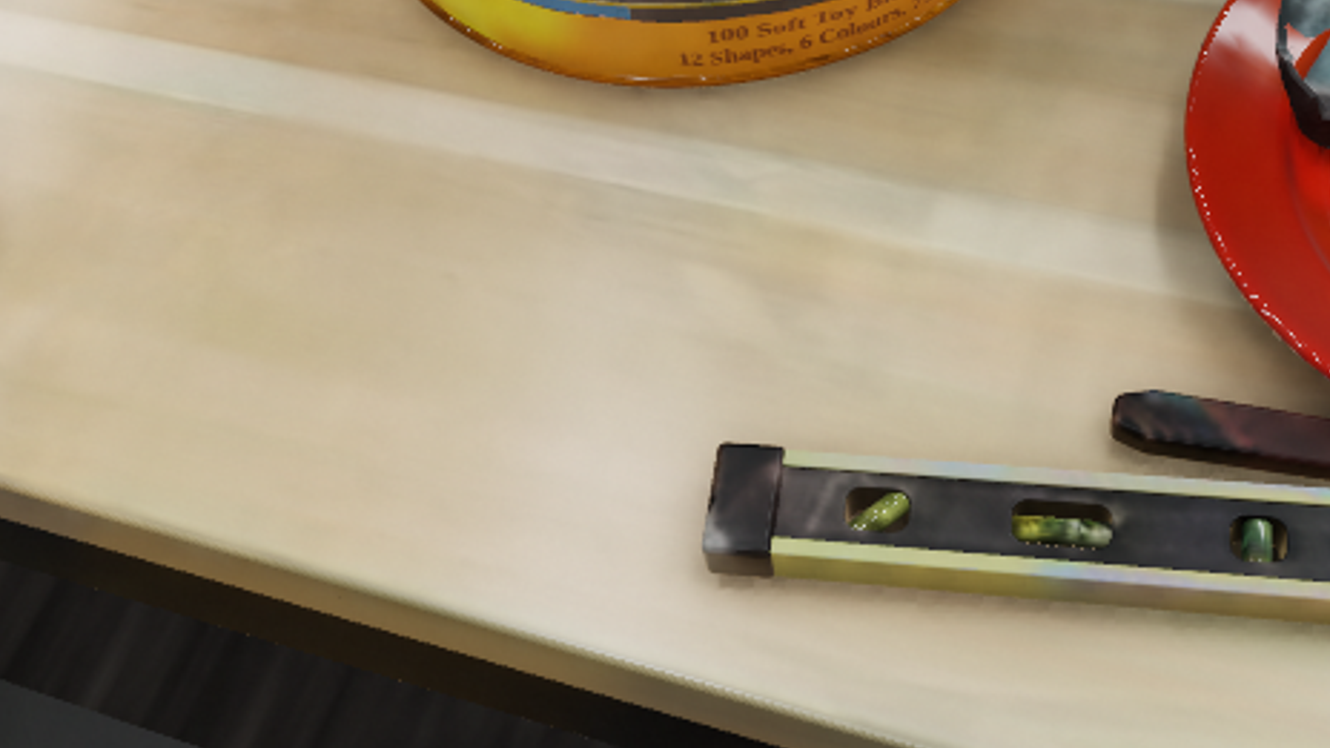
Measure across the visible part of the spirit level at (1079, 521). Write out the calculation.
Actual size: about 4.1 cm
Edges: (1074, 601), (1083, 470)
Size in the image = sqrt((1083 - 1074)^2 + (601 - 470)^2) = 131 px
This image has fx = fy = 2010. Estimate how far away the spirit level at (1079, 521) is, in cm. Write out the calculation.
Distance = focal length * actual size / size in the image = 2010 * 4.1 / 131 = 62.9 cm
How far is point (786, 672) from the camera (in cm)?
62.7
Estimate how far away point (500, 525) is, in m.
0.673
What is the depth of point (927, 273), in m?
0.698
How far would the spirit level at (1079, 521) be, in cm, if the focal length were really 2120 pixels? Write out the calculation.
Distance = focal length * actual size / size in the image = 2120 * 4.1 / 131 = 66.4 cm
